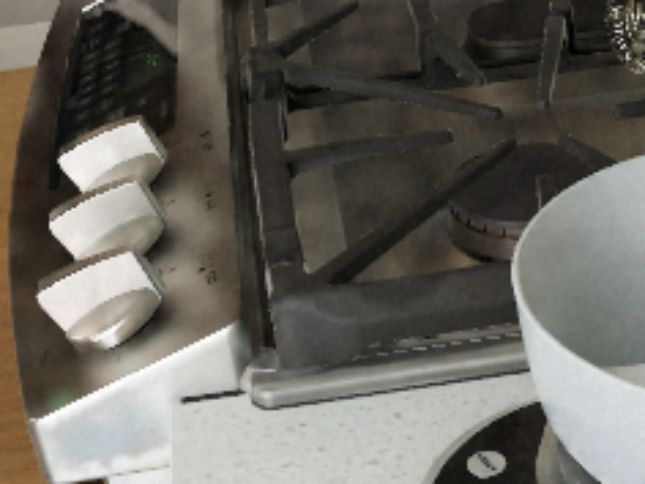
How far is the range knob @ <118, 277> from where the picture was taken (millimetres)?
About 660 mm
will need to grip the range knob @ <118, 277>, how wide is it
(Unit: millimetres)
About 51 mm
